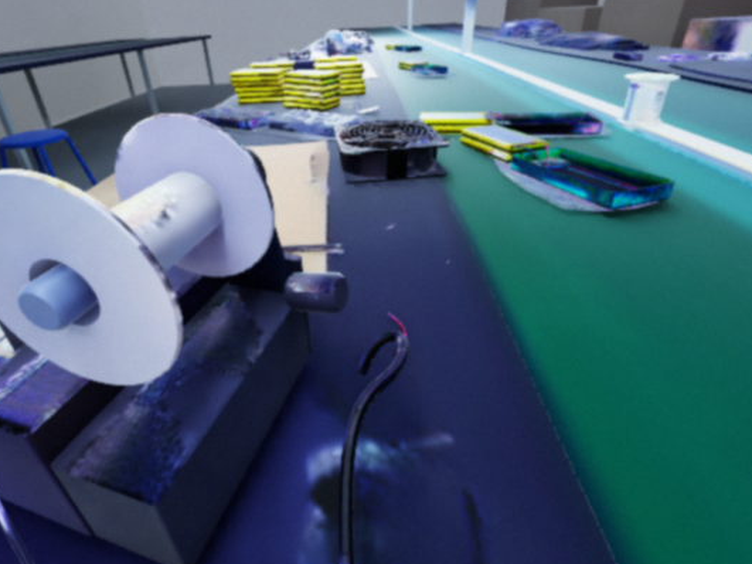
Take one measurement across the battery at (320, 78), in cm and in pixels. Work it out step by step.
True size ≈ 12.1 cm
Opposite edges: (284, 76), (340, 80)
Size in pixels = √((340 − 284)² + (80 − 76)²) = 56 px
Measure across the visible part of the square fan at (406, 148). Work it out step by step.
True size ≈ 12.7 cm
Opposite edges: (338, 154), (448, 145)
Size in pixels = √((448 − 338)² + (154 − 145)²) = 110 px
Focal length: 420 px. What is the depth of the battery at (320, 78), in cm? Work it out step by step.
Distance from the camera = focal length × true size / size in pixels = 420 × 12.1 / 56 = 90.8 cm
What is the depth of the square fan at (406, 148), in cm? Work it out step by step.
Distance from the camera = focal length × true size / size in pixels = 420 × 12.7 / 110 = 48.5 cm
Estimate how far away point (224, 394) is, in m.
0.159
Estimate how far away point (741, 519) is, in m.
0.162
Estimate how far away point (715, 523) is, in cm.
16.1
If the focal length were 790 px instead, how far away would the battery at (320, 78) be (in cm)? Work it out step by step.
Distance from the camera = focal length × true size / size in pixels = 790 × 12.1 / 56 = 170.7 cm
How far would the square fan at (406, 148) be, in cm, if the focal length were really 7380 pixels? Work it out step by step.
Distance from the camera = focal length × true size / size in pixels = 7380 × 12.7 / 110 = 852.1 cm
